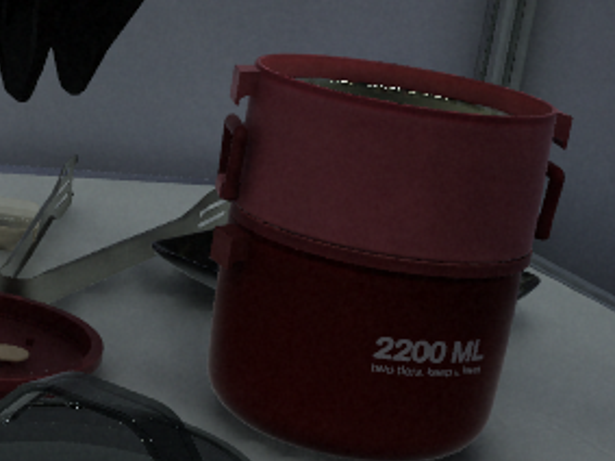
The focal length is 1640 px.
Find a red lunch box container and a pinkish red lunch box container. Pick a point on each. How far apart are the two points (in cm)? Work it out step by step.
Red lunch box container: at (333, 355), depth ≈ 73.7 cm
Pinkish red lunch box container: at (418, 177), depth ≈ 71.5 cm
Difference in the image plane ≈ 8.7 cm
Depth difference = 73.7 − 71.5 = 2.2 cm
Distance = √(difference in the image plane² + depth difference²) = √(8.7² + 2.2²) = 9.0 cm
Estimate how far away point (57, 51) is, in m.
0.795
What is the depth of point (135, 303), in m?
0.962
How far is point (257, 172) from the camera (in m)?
0.755
